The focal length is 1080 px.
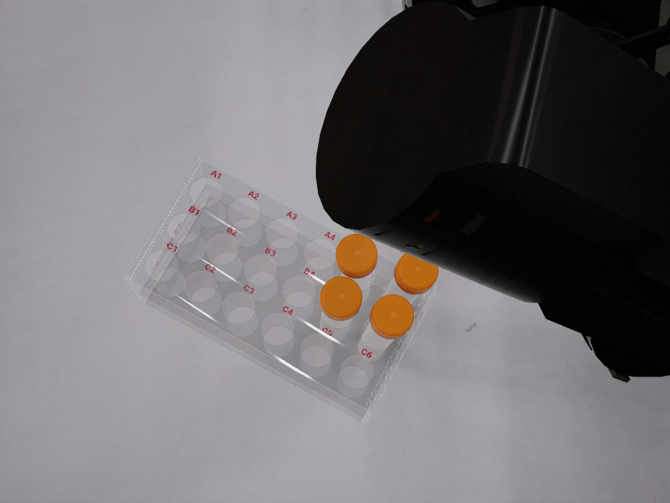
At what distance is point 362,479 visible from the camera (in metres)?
0.627

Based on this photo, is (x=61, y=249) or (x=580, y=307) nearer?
(x=580, y=307)

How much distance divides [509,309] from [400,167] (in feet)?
1.410

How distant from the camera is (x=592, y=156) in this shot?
22.4 centimetres

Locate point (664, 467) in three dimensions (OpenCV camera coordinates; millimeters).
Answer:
(194, 127, 633)

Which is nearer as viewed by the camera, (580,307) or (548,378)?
(580,307)

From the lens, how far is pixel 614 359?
0.963 ft

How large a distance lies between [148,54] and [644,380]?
0.368 meters

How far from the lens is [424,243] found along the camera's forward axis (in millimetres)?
245

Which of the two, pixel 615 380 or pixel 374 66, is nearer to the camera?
pixel 374 66

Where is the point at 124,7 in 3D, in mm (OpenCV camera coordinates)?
(-136, -157, 694)

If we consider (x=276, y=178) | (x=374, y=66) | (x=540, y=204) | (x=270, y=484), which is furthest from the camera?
(x=276, y=178)

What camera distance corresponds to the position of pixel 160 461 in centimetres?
62.6

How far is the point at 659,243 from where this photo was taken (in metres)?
0.237

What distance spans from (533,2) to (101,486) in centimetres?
40.7

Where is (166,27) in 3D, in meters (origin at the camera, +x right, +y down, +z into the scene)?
(-0.108, -0.144, 0.692)

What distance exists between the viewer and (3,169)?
2.178ft

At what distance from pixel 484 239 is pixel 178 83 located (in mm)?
471

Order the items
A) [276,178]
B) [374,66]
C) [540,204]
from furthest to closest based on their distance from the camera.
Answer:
[276,178], [374,66], [540,204]

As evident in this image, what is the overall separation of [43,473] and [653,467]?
0.356 m

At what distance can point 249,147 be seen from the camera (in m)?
0.675

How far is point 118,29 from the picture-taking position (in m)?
0.690

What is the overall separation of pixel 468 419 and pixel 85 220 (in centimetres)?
26.1
